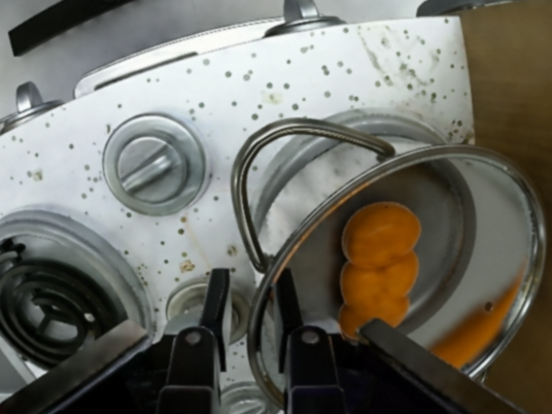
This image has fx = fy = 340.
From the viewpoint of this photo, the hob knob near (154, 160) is 14 cm away.
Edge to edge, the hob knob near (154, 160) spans 3 cm.
